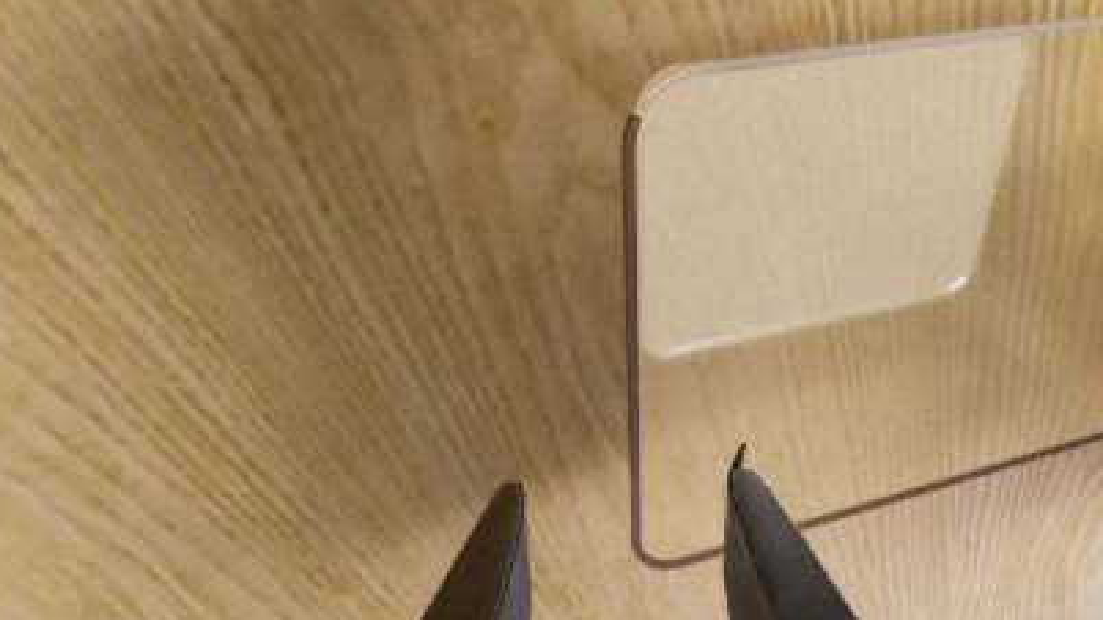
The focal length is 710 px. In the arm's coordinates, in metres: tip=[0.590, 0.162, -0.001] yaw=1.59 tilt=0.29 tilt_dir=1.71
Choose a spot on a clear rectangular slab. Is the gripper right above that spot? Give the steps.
Clear rectangular slab: at (945, 209)
Going straight down, the gripper lands at: (529, 247)
Offset right in the image: about 0.112 m
Offset up in the image: about -0.007 m, after correcting for the viewing angle (in raw pixels, the point is above the landing spot)
Image right, in the arm's axes = (cos(yaw), sin(yaw)) = (cos(1.59), sin(1.59)) = (-0.019, 1.000)
Image up, in the arm's axes = (-sin(yaw), cos(yaw)) = (-1.000, -0.019)
Move = offset right * image right + offset up * image up = 0.112 * (-0.019, 1.000) + (-0.007) * (-1.000, -0.019) = (0.005, 0.112) m
Target = tip + move = (0.590, 0.162) + (0.005, 0.112) = (0.595, 0.274) m
Distance to move = sqrt(0.005^2 + 0.112^2) = 0.112 m
Lined up (within 0.02 m)? 0.112 >= 0.02, so no
